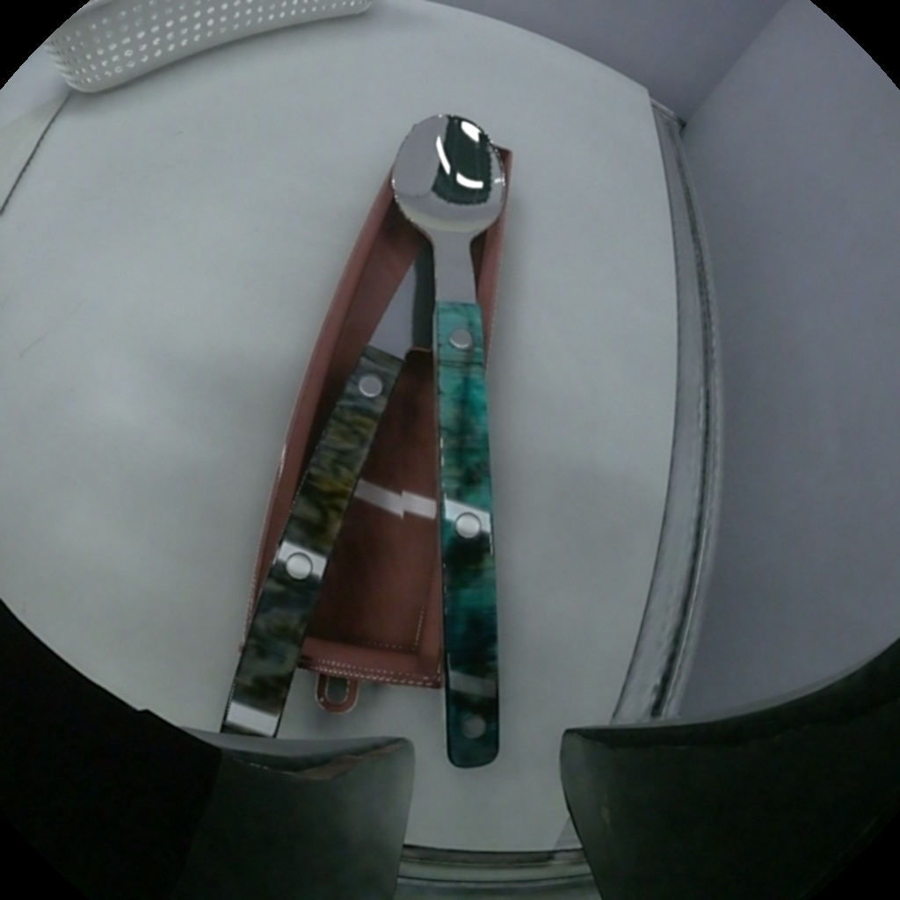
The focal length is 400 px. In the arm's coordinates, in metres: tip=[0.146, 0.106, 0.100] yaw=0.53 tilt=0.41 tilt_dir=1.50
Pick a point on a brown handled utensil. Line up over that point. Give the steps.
Brown handled utensil: at (359, 403)
Where the gripper would land: (480, 717)
Offset right in the picture ~ -0.027 m
Offset up in the picture ~ 0.073 m
Picture right, in the arm's axes = (cos(yaw), sin(yaw)) = (cos(0.53), sin(0.53)) = (0.863, 0.506)
Picture up, in the arm's axes = (-sin(yaw), cos(yaw)) = (-0.506, 0.863)
Move = offset right * picture right + offset up * picture up = -0.027 * (0.863, 0.506) + 0.073 * (-0.506, 0.863) = (-0.060, 0.049) m
Goal = tip + move = (0.146, 0.106) + (-0.060, 0.049) = (0.086, 0.155) m
Length of the move = sqrt((-0.060)**2 + 0.049**2) = 0.077 m
Lined up before the move (within 0.02 m)? 0.077 >= 0.02, so no
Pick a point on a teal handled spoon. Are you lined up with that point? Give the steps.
Teal handled spoon: at (459, 166)
Where the gripper would land: (480, 717)
Offset right in the picture ~ -0.002 m
Offset up in the picture ~ 0.179 m
Picture right, in the arm's axes = (cos(yaw), sin(yaw)) = (cos(0.53), sin(0.53)) = (0.863, 0.506)
Picture up, in the arm's axes = (-sin(yaw), cos(yaw)) = (-0.506, 0.863)
Move = offset right * picture right + offset up * picture up = -0.002 * (0.863, 0.506) + 0.179 * (-0.506, 0.863) = (-0.092, 0.153) m
Goal = tip + move = (0.146, 0.106) + (-0.092, 0.153) = (0.054, 0.259) m
Length of the move = sqrt((-0.092)**2 + 0.153**2) = 0.179 m
Lined up (within 0.02 m)? 0.179 >= 0.02, so no
